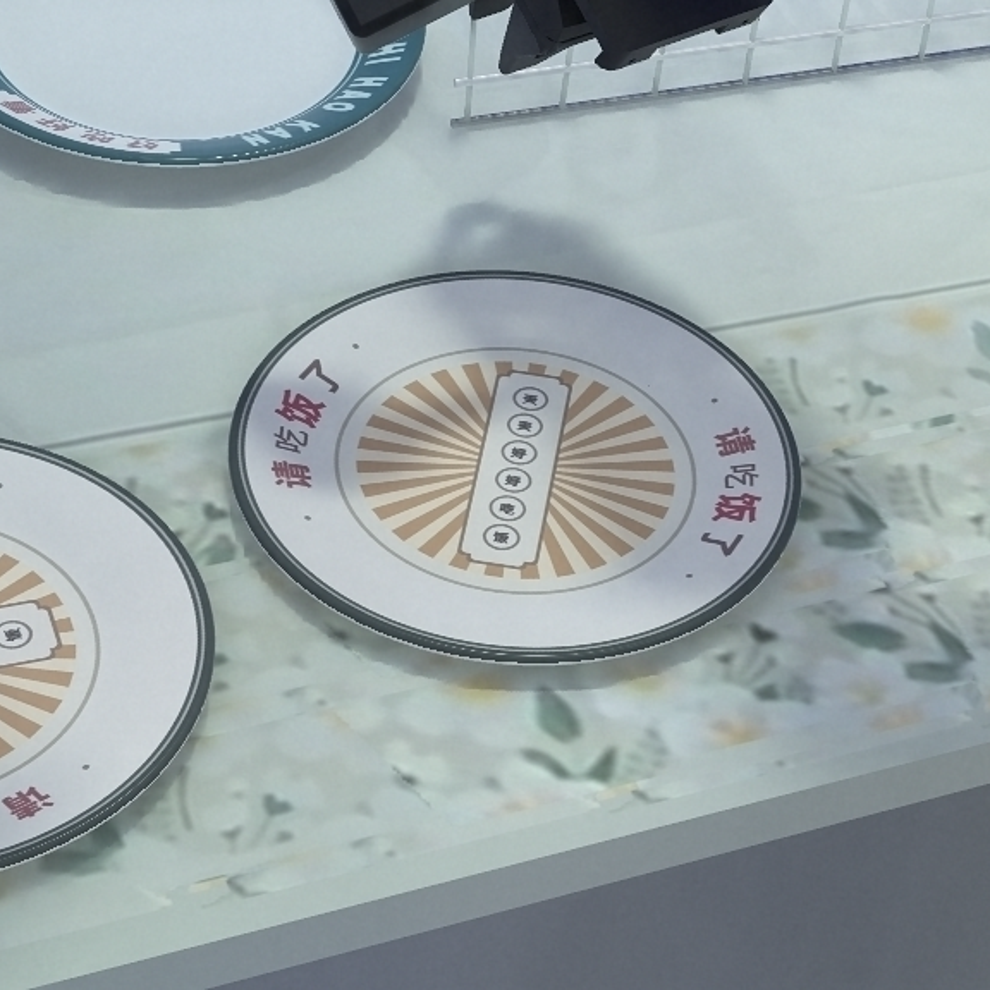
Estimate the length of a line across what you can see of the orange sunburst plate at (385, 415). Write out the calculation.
Actual size ≈ 18.0 cm
Edges: (229, 467), (800, 467)
Size in pixels = 800 − 229 = 571 px
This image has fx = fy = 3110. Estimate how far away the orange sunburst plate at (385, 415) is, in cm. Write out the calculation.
Distance = focal length × actual size ÷ size in pixels = 3110 × 18.0 ÷ 571 = 98.0 cm
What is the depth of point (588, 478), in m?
0.985
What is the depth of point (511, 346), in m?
1.028
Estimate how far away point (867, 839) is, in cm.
93.7
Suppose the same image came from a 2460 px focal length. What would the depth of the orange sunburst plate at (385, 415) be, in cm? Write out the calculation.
Distance = focal length × actual size ÷ size in pixels = 2460 × 18.0 ÷ 571 = 77.5 cm
